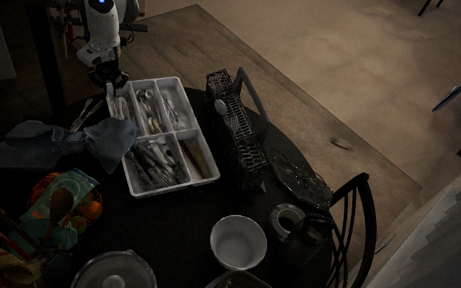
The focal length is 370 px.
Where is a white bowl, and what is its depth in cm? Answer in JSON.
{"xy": [238, 232], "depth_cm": 110.9}
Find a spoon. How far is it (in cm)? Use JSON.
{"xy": [153, 125], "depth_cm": 130.5}
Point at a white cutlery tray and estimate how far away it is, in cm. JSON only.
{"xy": [159, 86], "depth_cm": 145.1}
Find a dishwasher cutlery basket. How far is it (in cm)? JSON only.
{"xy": [221, 127], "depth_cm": 128.0}
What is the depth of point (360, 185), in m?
1.23
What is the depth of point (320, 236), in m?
0.89
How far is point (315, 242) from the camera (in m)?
0.90
